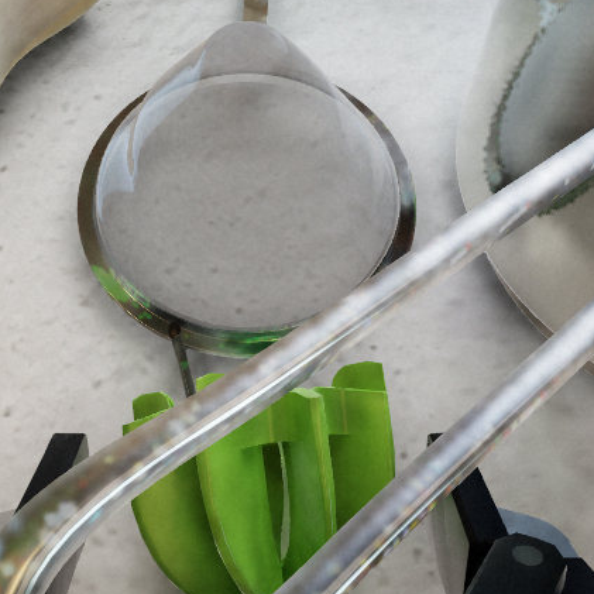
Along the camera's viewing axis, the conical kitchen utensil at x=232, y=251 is 0.190 m out.
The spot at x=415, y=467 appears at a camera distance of 0.083 m.
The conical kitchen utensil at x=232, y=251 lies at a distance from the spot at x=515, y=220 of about 0.092 m.
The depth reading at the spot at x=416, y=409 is 0.204 m.
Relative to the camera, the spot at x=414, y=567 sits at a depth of 0.184 m.
